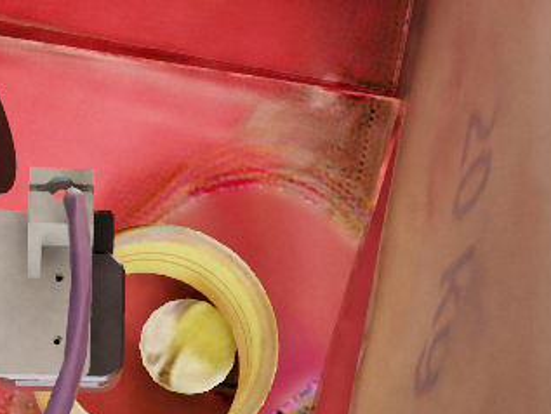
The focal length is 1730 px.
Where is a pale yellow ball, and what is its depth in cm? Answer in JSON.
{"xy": [188, 345], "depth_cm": 65.9}
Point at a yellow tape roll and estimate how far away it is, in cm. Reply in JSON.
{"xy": [216, 280], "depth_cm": 67.0}
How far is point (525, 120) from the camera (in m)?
0.515
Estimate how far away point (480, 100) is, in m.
0.582
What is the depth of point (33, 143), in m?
0.708
